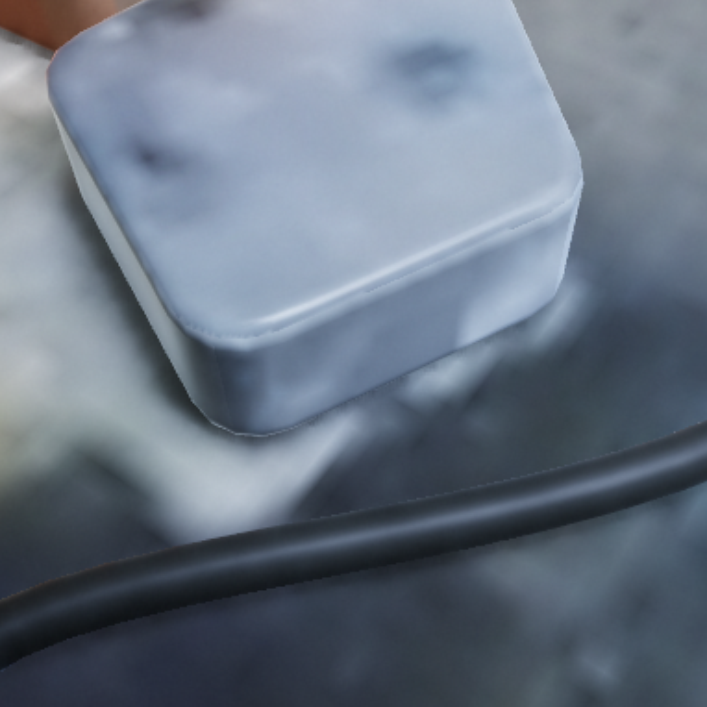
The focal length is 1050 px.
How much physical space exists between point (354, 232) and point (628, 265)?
60 millimetres

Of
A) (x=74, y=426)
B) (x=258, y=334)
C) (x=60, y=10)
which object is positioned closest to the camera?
(x=258, y=334)

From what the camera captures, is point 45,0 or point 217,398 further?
point 45,0

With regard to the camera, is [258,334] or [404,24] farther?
[404,24]

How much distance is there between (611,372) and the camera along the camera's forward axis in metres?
0.173

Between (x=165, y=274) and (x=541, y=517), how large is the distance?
0.064 metres

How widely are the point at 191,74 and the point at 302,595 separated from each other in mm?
85

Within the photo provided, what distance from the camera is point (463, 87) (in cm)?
16.8

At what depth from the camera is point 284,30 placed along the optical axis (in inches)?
6.98

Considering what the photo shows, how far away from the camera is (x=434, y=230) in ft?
0.497

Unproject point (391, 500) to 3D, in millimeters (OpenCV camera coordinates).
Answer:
(6, 23, 162)

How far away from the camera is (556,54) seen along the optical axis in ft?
0.714

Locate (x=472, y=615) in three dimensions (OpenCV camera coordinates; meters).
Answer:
(0.017, 0.037, 0.151)

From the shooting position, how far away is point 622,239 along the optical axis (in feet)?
0.621

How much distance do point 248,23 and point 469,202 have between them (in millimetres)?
55

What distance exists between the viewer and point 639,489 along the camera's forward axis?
15.2 cm

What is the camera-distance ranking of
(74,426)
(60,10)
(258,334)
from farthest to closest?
1. (60,10)
2. (74,426)
3. (258,334)

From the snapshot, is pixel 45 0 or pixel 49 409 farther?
pixel 45 0

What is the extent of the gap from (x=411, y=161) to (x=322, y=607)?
6.8 centimetres

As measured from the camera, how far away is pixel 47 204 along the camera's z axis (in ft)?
0.648

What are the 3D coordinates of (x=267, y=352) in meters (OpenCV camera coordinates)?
(-0.012, 0.000, 0.147)

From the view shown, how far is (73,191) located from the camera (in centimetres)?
19.9

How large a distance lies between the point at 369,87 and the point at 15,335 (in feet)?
0.241
